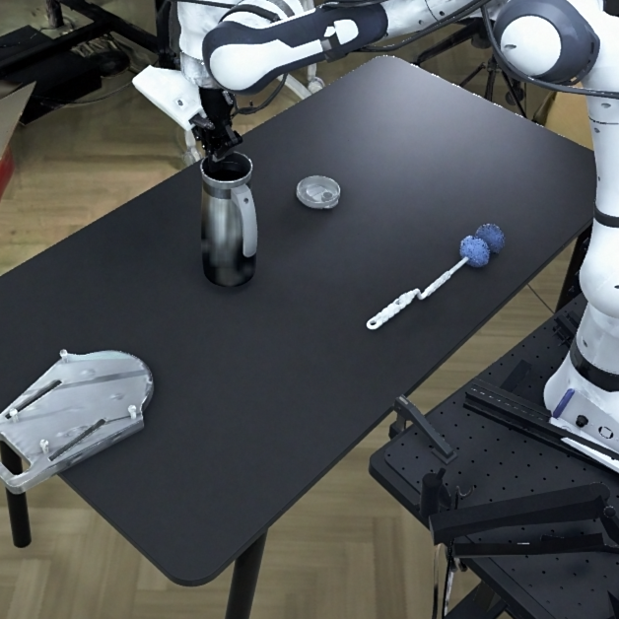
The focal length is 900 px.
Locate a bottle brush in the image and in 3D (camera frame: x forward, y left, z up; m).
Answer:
(476, 247), at (1.633, -0.302, 0.111)

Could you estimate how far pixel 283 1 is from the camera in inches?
47.90

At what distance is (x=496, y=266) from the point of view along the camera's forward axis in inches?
66.06

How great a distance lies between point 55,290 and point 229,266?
318 mm

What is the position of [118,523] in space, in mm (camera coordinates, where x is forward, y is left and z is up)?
(1277, 267, -301)

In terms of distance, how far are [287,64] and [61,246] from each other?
0.700 metres

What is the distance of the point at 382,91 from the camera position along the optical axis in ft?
6.816

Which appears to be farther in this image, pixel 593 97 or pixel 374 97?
pixel 374 97

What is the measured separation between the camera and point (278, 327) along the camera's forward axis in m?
1.549

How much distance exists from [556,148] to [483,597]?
96.8 centimetres

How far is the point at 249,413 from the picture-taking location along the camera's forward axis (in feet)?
4.658

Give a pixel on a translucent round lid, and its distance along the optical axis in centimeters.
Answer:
(326, 187), 181.6 centimeters

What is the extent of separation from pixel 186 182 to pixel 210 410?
0.577 m

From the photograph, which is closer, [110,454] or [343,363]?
[110,454]

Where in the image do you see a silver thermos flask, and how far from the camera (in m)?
(219, 188), 1.418 m

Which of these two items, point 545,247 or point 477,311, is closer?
point 477,311

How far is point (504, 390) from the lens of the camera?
1.419 m

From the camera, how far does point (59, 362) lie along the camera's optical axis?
145.0 centimetres

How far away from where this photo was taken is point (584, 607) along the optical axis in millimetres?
1223

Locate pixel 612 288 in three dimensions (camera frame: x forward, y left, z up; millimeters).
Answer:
(1100, -369, 26)
